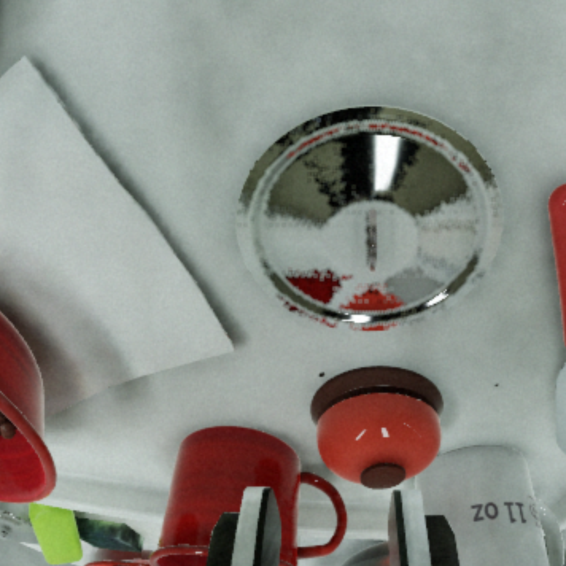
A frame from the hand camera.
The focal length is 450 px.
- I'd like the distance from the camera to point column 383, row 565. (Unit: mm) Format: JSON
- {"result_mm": 328}
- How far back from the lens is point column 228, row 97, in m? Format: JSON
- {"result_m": 0.14}
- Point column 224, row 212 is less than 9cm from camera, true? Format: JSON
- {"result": false}
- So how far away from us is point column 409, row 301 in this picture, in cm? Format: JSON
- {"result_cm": 18}
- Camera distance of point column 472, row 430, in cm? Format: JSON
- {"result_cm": 24}
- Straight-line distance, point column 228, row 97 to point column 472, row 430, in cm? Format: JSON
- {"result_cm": 22}
